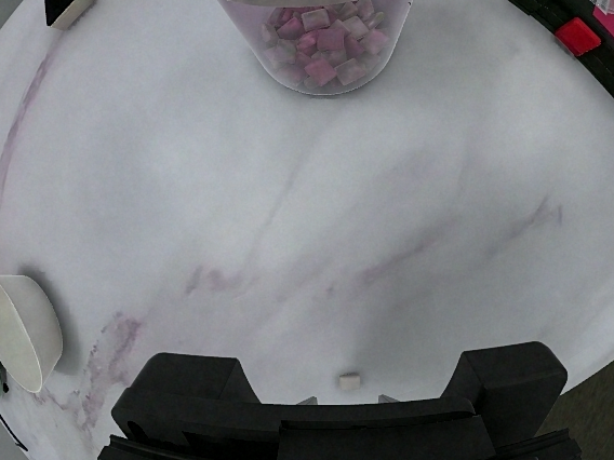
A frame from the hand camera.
The planar move that aligns the end effector with the white bowl at (26, 328) is 10.2 in to the left and 0.7 in up.
Along the tool axis, the white bowl at (26, 328) sits beyond the tool tip by 0.3 in.
Measured at the fingertips, my distance to the spot at pixel (107, 77) is 10.8 in.
The spot at pixel (159, 192) is located 6.8 in from the end effector's fingertips.
The spot at pixel (359, 353) lies roughly 2.0 in from the fingertips.
